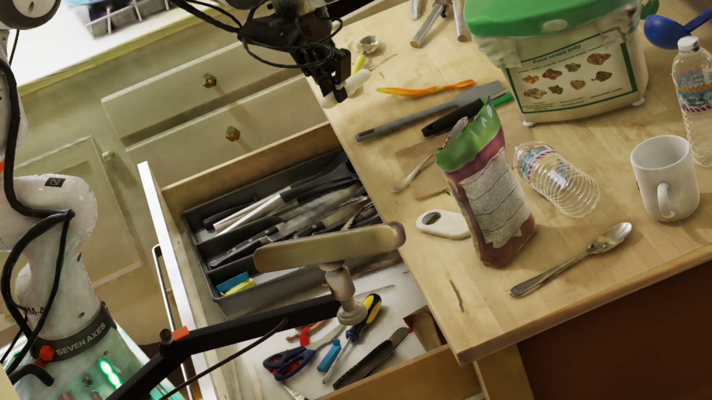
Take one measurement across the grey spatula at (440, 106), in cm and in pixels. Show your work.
True size ≈ 25.8 cm
Edge pixels: (354, 136), (502, 85)
Size in the image = √((502 - 354)² + (136 - 85)²) = 157 px
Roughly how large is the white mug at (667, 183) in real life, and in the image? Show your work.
True size ≈ 12.0 cm
Edge pixels: (656, 136), (677, 220)
Size in the image = √((677 - 656)² + (220 - 136)²) = 87 px
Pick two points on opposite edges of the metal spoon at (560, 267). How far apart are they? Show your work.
True size ≈ 19.6 cm
Edge pixels: (512, 297), (631, 225)
Size in the image = √((631 - 512)² + (297 - 225)²) = 139 px
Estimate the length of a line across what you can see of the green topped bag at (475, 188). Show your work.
True size ≈ 9.2 cm
Edge pixels: (454, 198), (513, 172)
Size in the image = √((513 - 454)² + (198 - 172)²) = 64 px
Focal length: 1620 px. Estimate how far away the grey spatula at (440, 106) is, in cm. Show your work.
Depth = focal length × true size / size in the image = 1620 × 25.8 / 157 = 266.2 cm
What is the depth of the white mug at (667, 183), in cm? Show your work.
Depth = focal length × true size / size in the image = 1620 × 12.0 / 87 = 223.4 cm
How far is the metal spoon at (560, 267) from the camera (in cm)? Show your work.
Depth = focal length × true size / size in the image = 1620 × 19.6 / 139 = 228.4 cm
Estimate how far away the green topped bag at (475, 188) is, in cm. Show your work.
Depth = focal length × true size / size in the image = 1620 × 9.2 / 64 = 232.9 cm
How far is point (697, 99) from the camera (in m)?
2.243
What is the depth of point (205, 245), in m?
2.863
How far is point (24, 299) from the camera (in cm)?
239.7
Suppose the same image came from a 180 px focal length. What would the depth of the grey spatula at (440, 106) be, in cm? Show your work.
Depth = focal length × true size / size in the image = 180 × 25.8 / 157 = 29.6 cm
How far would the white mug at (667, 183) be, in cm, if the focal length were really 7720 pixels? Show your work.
Depth = focal length × true size / size in the image = 7720 × 12.0 / 87 = 1064.8 cm
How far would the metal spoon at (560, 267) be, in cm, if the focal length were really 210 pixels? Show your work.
Depth = focal length × true size / size in the image = 210 × 19.6 / 139 = 29.6 cm
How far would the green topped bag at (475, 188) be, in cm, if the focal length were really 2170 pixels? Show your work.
Depth = focal length × true size / size in the image = 2170 × 9.2 / 64 = 311.9 cm
